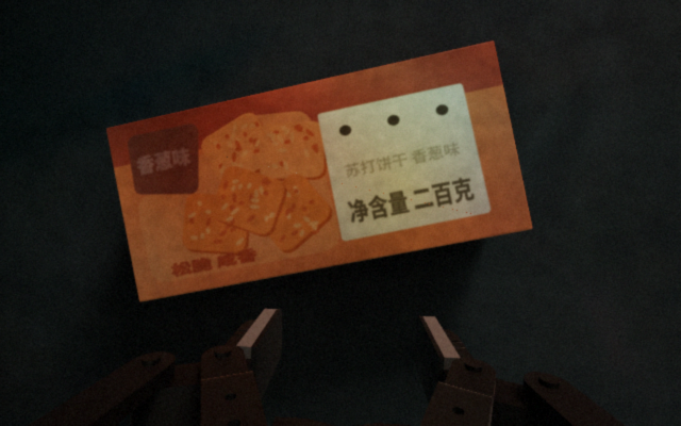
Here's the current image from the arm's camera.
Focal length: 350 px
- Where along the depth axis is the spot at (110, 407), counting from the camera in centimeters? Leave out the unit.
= 7.8
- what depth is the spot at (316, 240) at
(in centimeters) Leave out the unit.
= 16.8
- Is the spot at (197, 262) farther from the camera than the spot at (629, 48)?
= Nope
